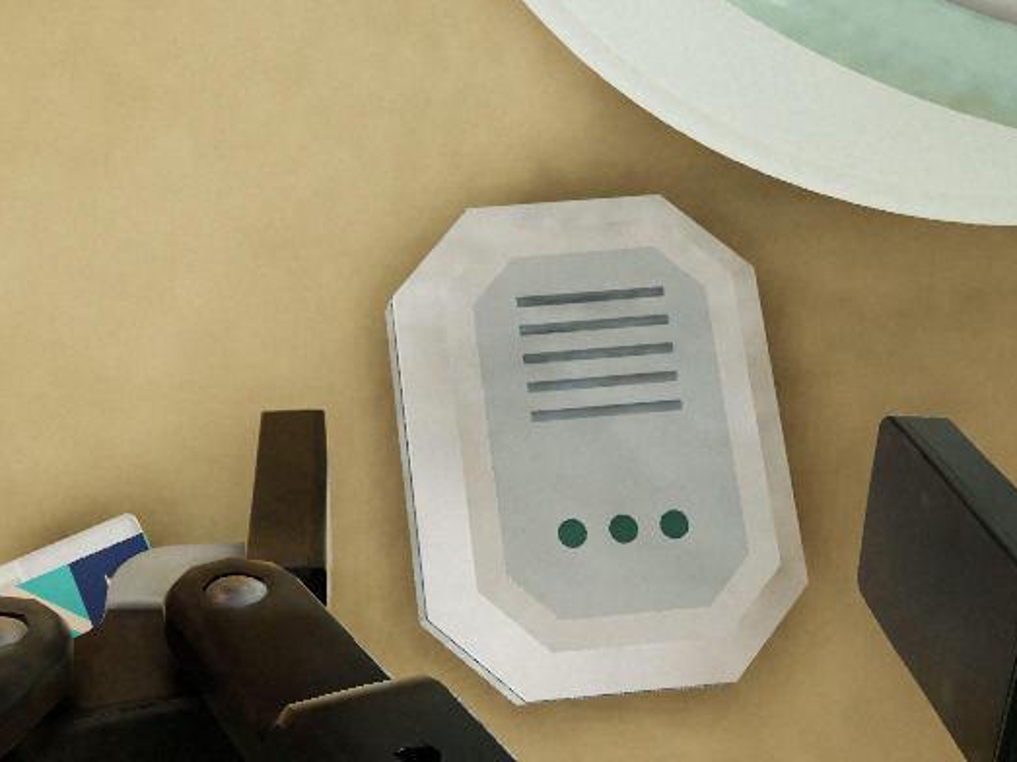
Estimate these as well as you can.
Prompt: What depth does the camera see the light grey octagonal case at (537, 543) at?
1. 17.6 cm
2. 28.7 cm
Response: 1. 17.6 cm

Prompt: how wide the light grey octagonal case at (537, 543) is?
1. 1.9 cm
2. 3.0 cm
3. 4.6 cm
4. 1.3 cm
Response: 3. 4.6 cm

